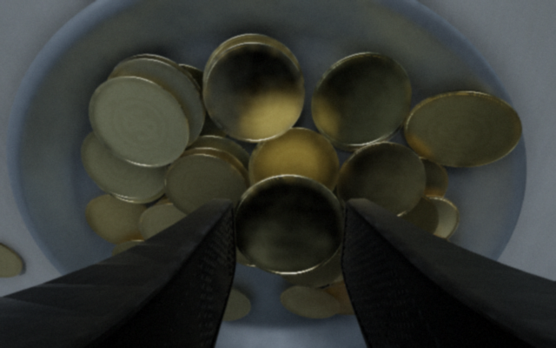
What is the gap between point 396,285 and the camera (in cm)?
5.2

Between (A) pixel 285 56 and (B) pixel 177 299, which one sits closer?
(B) pixel 177 299

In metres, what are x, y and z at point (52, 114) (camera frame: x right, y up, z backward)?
(-0.078, 0.021, -0.101)

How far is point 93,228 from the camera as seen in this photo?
142mm

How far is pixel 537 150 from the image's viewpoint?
0.117 meters

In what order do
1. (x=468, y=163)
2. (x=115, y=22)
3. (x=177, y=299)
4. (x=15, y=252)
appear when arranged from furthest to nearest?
1. (x=15, y=252)
2. (x=468, y=163)
3. (x=115, y=22)
4. (x=177, y=299)

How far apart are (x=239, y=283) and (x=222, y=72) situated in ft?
0.392

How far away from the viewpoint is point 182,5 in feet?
0.265

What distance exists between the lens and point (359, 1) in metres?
0.076

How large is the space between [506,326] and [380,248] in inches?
1.24

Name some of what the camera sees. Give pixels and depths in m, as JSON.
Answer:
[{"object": "gold coin", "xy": [152, 120], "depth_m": 0.102}]

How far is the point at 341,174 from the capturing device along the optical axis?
0.115m

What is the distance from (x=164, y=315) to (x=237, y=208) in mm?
49

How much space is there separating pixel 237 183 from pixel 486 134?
88 mm

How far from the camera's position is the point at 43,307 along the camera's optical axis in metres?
0.030

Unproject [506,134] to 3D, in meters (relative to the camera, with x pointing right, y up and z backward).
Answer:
(0.071, 0.012, -0.092)

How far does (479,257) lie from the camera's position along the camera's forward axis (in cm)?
4.6
